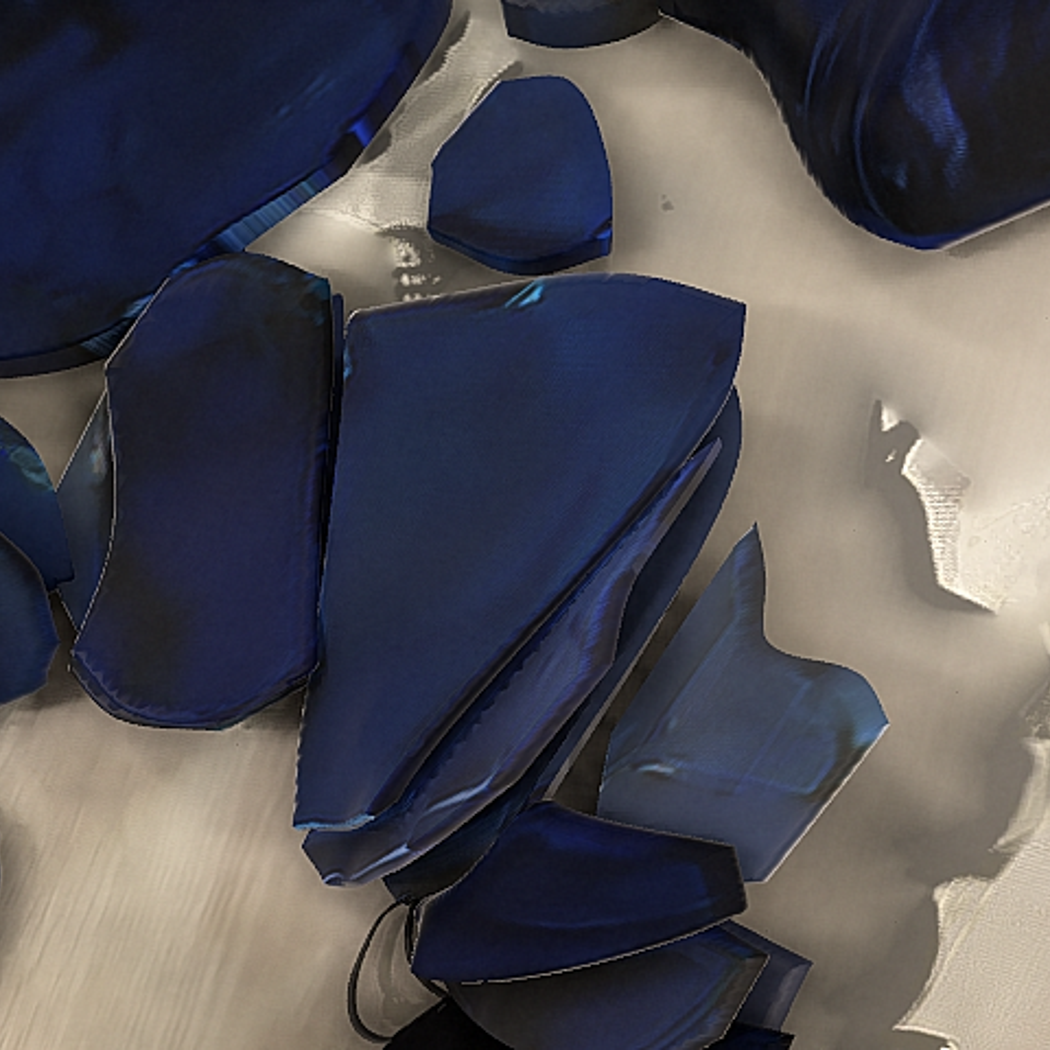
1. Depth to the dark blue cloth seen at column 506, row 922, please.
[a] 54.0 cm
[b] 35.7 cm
[a] 54.0 cm
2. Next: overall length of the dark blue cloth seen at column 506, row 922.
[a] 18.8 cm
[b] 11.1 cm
[b] 11.1 cm
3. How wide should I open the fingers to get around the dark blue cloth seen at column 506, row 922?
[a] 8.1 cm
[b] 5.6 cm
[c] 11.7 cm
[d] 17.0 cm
[b] 5.6 cm
